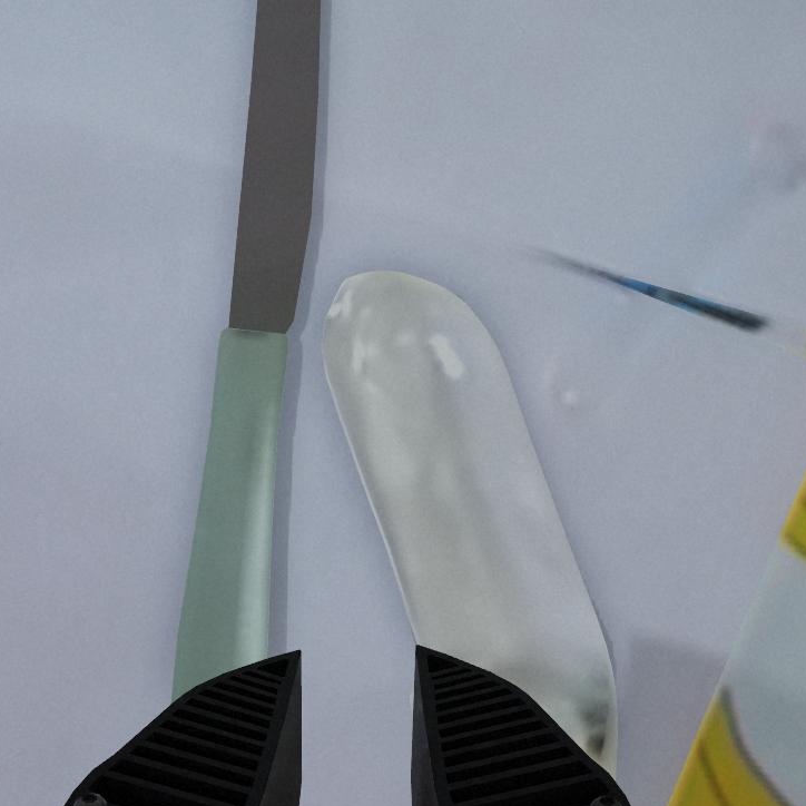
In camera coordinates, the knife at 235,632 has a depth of 28.9 centimeters.
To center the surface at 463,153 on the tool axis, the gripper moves 2.0 centimeters right and 7.2 centimeters up.
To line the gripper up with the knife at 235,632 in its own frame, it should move 2.9 centimeters left and 2.7 centimeters down.
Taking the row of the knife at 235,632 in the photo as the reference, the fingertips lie below it.
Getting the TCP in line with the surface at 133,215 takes 5.0 centimeters left and 6.0 centimeters up.
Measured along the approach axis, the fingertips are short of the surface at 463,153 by 11.2 centimeters.
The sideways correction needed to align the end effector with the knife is 2.9 centimeters left.
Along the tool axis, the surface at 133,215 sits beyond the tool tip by 10.5 centimeters.
